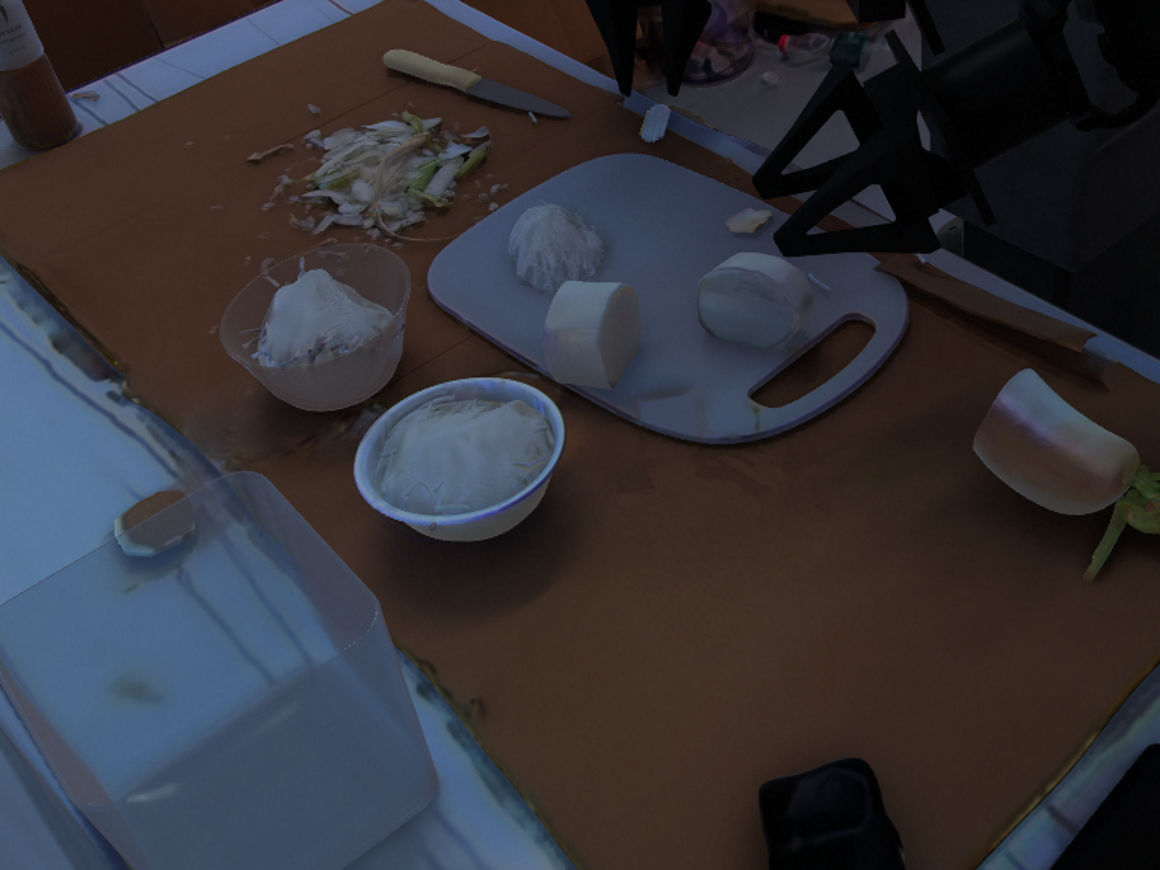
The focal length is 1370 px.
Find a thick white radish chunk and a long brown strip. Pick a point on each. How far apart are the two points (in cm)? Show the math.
Thick white radish chunk: pixel (746, 301), depth ~ 82.0 cm
Long brown strip: pixel (999, 308), depth ~ 83.5 cm
Offset across the image ~ 15.4 cm
Depth offset = 83.5 - 82.0 = 1.5 cm
Total distance = sqrt(offset across the image**2 + depth offset**2) = sqrt(15.4**2 + 1.5**2) = 15.5 cm
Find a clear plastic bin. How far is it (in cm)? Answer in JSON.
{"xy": [283, 718], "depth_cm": 53.7}
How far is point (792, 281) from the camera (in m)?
0.81
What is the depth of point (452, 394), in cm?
78.6
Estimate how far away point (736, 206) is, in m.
0.95
